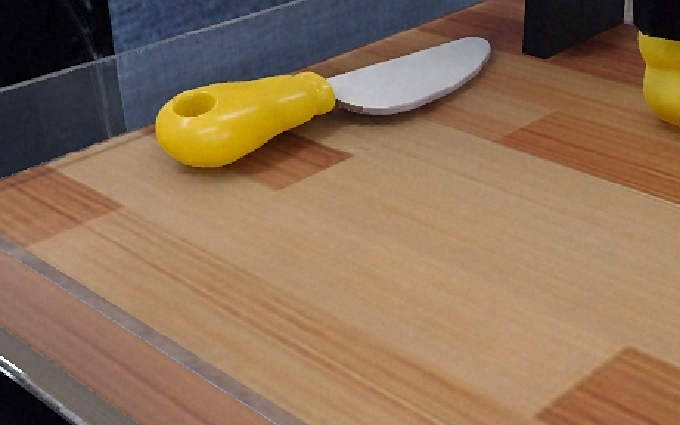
how much farther pixel <416, 56> is than the knife at <269, 102> - 5.0 cm
pixel <196, 105> distance from viewpoint - 31.0 cm
estimated depth of pixel <649, 46> - 30.4 cm
Euclidean distance the knife at <269, 102> to pixel <238, 123> - 1.4 cm
